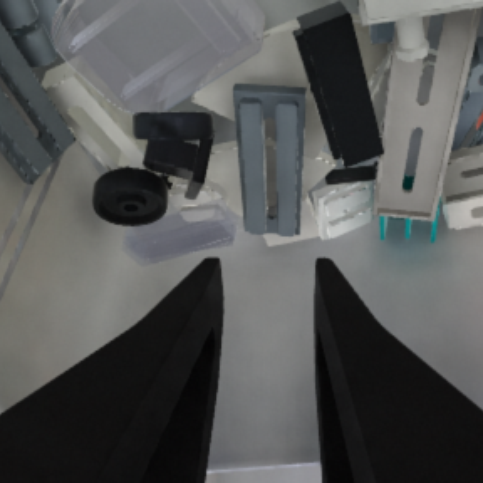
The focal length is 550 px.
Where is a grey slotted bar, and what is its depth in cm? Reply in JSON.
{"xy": [290, 116], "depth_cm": 12.2}
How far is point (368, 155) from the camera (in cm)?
12.6
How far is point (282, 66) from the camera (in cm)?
12.4
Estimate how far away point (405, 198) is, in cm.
13.8
